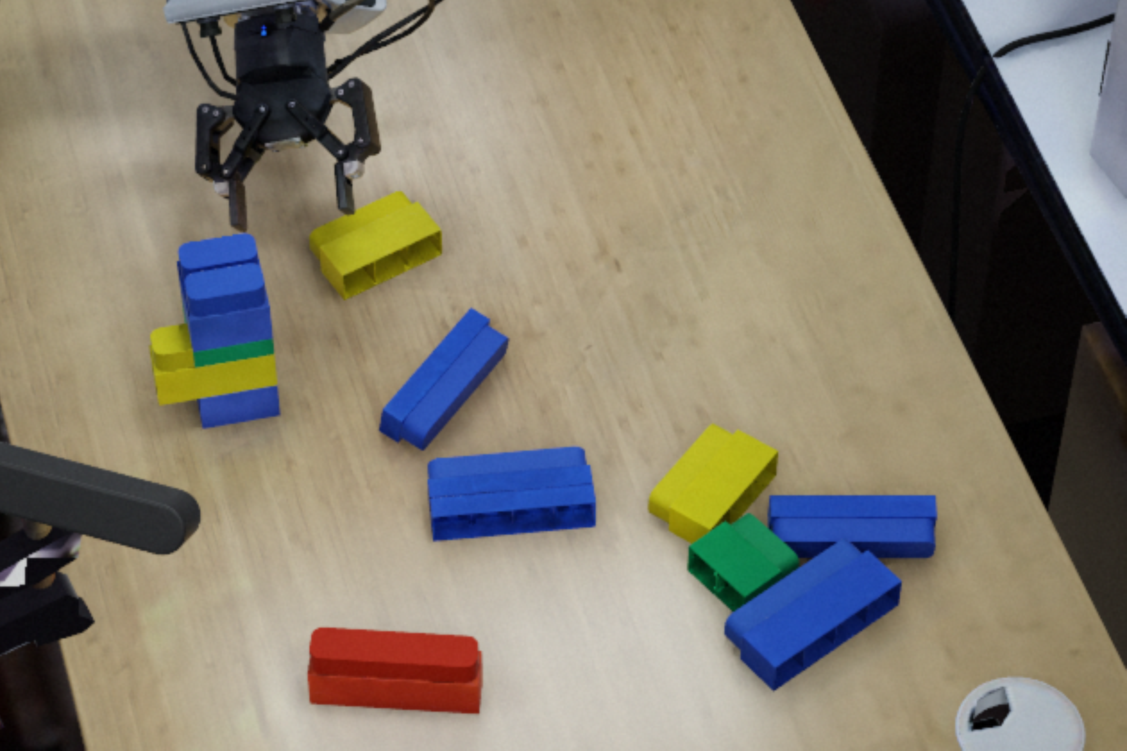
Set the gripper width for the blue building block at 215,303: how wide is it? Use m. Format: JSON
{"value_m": 0.06}
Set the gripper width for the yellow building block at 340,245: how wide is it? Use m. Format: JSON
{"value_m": 0.06}
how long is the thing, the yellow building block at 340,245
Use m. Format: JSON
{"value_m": 0.10}
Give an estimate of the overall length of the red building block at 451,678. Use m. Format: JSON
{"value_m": 0.13}
